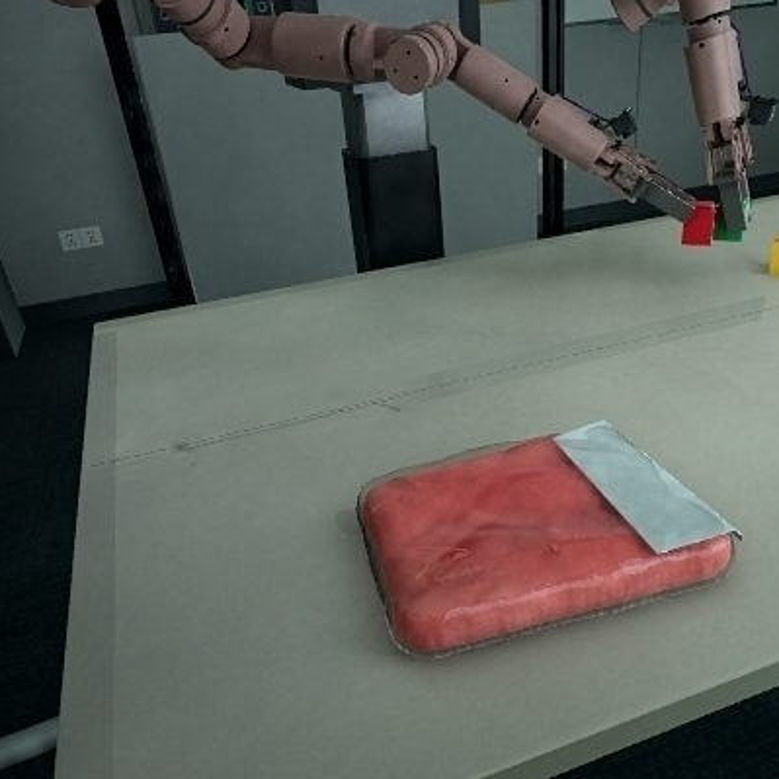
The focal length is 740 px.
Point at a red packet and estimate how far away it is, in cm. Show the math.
Pixel: (451, 551)
Opposite edges: (373, 574), (691, 492)
Span in pixels = √((691 - 373)² + (574 - 492)²) = 328 px
True span ≈ 20.4 cm
Distance = focal length · true span / span in pixels = 740 · 20.4 / 328 = 46.0 cm
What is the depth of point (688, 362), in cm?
70.4
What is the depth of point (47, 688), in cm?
146.8
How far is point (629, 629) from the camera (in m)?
0.41
